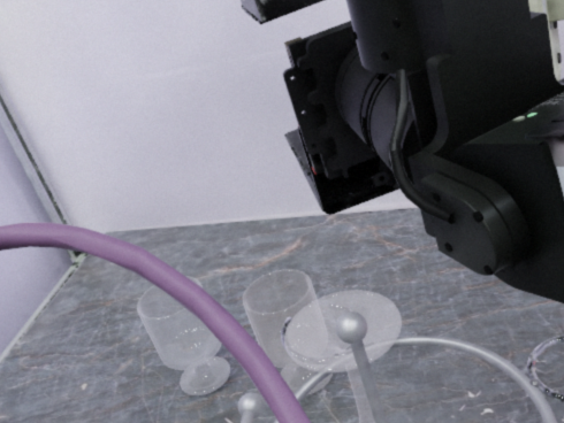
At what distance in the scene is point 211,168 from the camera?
1039mm

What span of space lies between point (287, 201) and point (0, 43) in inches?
17.62

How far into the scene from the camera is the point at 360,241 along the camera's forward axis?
922 millimetres

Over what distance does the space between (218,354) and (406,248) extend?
0.263 m

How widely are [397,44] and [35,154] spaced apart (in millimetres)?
906

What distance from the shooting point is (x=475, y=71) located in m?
0.264

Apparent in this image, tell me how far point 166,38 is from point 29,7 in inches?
7.46

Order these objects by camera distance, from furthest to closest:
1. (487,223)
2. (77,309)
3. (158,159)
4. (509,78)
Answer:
(158,159), (77,309), (509,78), (487,223)

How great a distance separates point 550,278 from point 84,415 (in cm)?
65.6

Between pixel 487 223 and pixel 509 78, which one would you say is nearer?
pixel 487 223

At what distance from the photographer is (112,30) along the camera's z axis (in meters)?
0.959

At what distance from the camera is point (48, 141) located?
108.8cm

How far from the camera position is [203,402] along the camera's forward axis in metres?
0.747

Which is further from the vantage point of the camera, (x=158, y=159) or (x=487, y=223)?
(x=158, y=159)

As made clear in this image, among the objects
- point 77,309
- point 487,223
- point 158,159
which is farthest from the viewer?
point 158,159

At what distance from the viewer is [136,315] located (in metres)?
0.919

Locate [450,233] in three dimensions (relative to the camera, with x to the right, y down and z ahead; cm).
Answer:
(6.0, 0.8, 25.5)

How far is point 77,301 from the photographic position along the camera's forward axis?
98.6cm

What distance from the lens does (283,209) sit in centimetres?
104.7

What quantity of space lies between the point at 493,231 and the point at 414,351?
1.699 ft

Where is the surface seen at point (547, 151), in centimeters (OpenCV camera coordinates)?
(7.7, -1.8, 21.1)

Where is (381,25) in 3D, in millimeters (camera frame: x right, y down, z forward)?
(38, -70, 277)
